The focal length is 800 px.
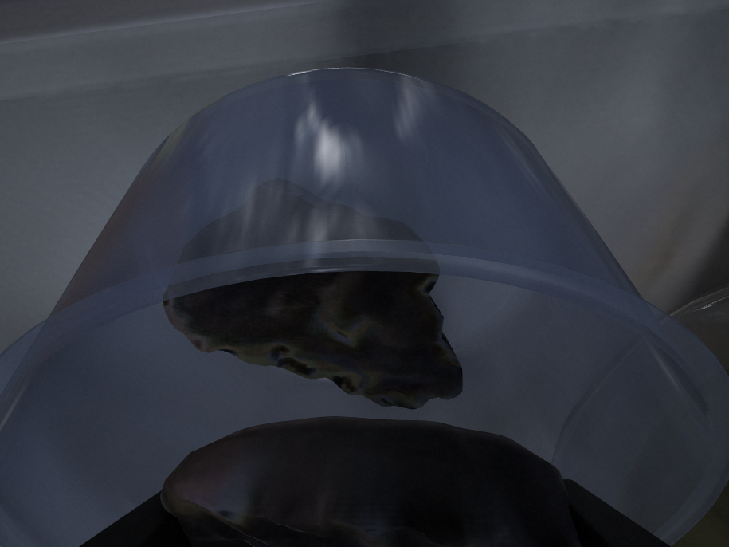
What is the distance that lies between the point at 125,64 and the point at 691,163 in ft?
0.464

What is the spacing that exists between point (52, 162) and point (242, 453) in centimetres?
10.2

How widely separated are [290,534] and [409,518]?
2.1cm

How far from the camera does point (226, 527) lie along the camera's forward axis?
0.455 feet

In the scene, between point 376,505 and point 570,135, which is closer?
point 376,505

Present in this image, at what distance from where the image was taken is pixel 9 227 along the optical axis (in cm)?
21.5

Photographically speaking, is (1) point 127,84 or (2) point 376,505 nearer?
(2) point 376,505

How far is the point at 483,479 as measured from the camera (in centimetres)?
13.7

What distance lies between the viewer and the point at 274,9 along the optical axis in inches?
6.76

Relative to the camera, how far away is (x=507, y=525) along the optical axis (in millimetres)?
133

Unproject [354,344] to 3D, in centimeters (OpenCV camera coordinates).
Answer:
(-0.3, 2.1, 23.2)

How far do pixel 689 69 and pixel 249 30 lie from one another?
0.332 feet

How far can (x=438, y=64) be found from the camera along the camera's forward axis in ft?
0.602

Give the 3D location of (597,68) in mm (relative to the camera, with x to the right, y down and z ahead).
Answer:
(54, -47, 186)

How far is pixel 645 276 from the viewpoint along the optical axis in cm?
23.9

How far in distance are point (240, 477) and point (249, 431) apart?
0.012m

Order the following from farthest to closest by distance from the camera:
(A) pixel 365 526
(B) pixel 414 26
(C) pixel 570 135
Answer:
(C) pixel 570 135 > (B) pixel 414 26 > (A) pixel 365 526

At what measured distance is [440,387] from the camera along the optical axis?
247 millimetres

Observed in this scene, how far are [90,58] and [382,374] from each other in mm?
121

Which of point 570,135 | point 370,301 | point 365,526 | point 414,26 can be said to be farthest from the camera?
point 370,301

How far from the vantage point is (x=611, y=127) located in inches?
7.81

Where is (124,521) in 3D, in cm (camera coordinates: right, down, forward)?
(-4.0, 4.2, 13.5)

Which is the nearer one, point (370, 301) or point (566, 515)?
point (566, 515)
